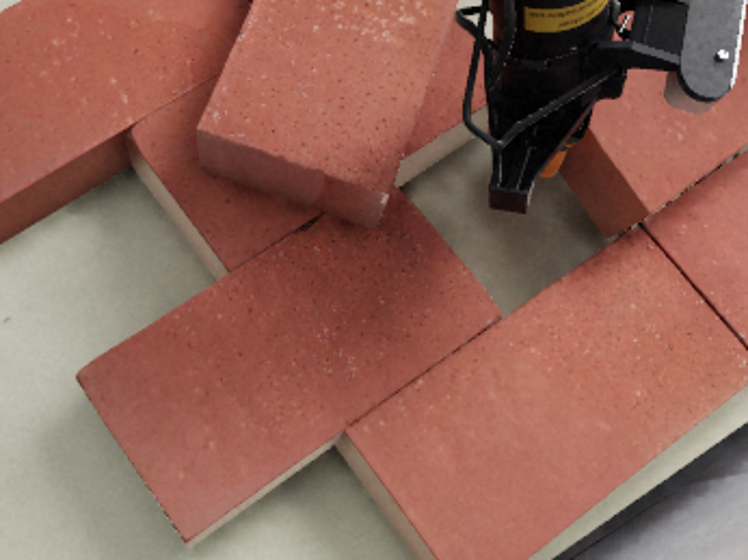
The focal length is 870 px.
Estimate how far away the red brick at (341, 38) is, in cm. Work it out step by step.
Real size ≈ 12.0 cm
Endpoints: (251, 5), (434, 72)
Size in pixels = sqrt((434 - 251)^2 + (72 - 5)^2) = 195 px
Distance from the camera = focal length * real size / size in pixels = 870 * 12.0 / 195 = 53.5 cm
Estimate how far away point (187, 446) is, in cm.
49.8
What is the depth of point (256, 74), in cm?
52.1
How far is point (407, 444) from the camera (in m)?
0.507
